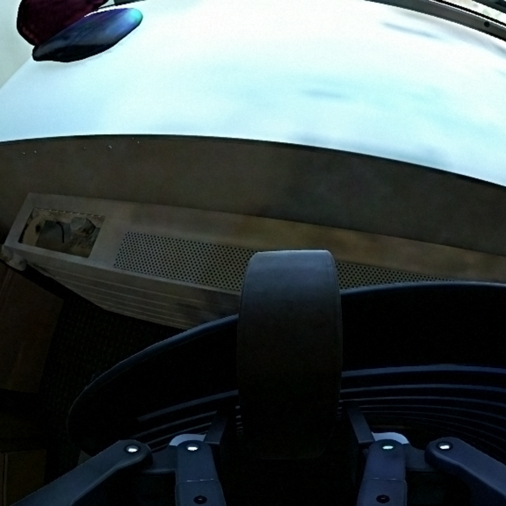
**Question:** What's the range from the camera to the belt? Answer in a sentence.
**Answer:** It's about 0.104 m away.

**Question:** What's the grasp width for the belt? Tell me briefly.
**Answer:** Close to 0.037 m.

